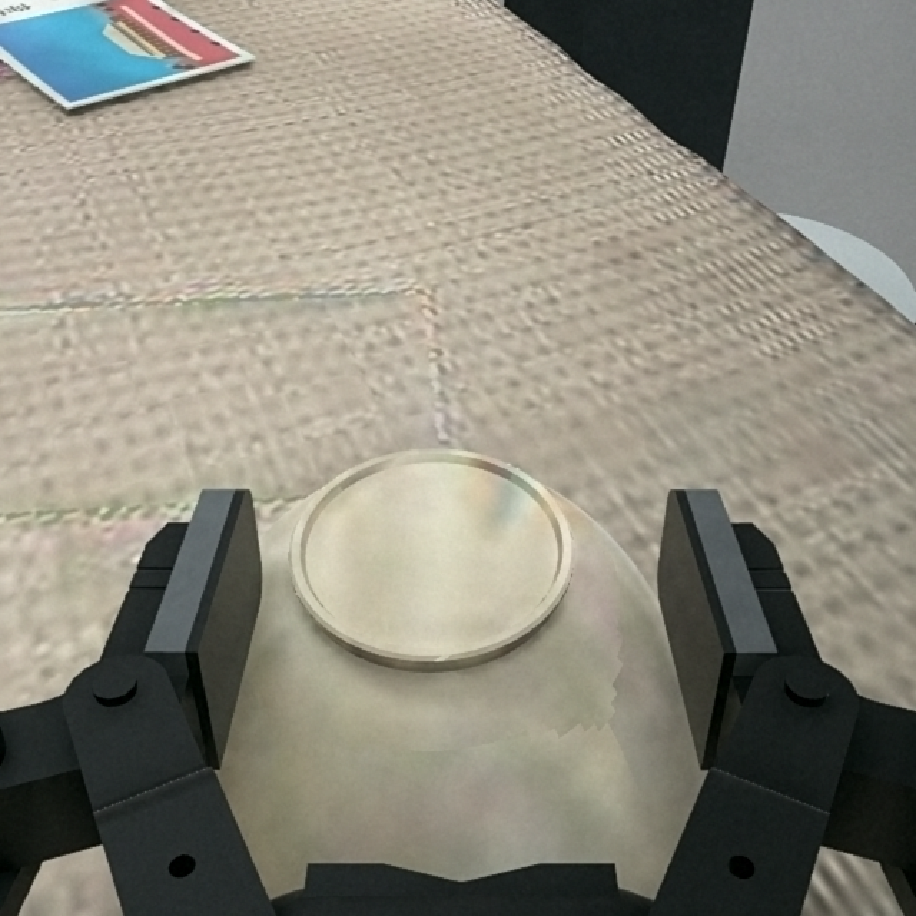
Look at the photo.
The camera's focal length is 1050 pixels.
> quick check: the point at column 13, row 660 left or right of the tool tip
Left
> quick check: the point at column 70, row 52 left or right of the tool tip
Left
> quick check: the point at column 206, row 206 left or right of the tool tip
Left
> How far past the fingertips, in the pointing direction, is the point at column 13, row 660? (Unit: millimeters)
Approx. 38 millimeters
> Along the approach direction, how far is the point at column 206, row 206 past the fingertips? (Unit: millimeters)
Approx. 244 millimeters
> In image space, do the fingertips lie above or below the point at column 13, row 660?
Above
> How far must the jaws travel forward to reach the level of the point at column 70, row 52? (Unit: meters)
Approx. 0.384 meters
